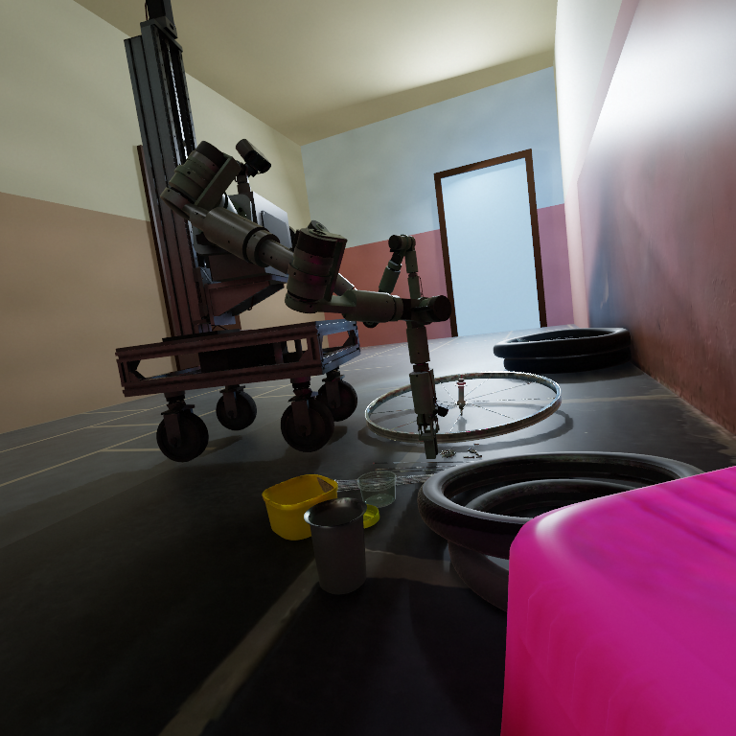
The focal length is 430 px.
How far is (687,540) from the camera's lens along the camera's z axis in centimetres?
20.1

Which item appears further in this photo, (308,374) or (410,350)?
(308,374)

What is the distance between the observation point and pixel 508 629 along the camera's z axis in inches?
8.90

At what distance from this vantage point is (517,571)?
0.694 ft

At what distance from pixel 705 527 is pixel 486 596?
0.362 metres

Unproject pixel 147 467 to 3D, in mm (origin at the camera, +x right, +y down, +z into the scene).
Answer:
(-685, 307, 1344)

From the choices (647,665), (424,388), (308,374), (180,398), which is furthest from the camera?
(180,398)

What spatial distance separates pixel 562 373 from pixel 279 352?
1358 millimetres

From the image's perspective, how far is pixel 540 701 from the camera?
0.193 meters

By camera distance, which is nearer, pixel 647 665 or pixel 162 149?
pixel 647 665

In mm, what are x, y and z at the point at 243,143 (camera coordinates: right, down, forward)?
(-356, -645, 1244)

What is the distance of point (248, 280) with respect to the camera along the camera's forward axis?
129.1cm

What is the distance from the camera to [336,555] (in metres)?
0.567

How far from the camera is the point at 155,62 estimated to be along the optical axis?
1.263m

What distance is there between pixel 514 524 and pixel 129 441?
1707 mm

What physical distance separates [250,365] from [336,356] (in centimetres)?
26.1

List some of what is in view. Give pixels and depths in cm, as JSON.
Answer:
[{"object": "spoked bicycle wheel", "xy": [502, 431], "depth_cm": 115.2}, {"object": "large black tyre", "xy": [451, 518], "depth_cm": 57.3}, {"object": "clear plastic cup", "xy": [373, 487], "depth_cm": 82.0}, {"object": "steel tumbler", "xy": [340, 571], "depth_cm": 57.0}]

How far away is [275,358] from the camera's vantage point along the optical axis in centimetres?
128.6
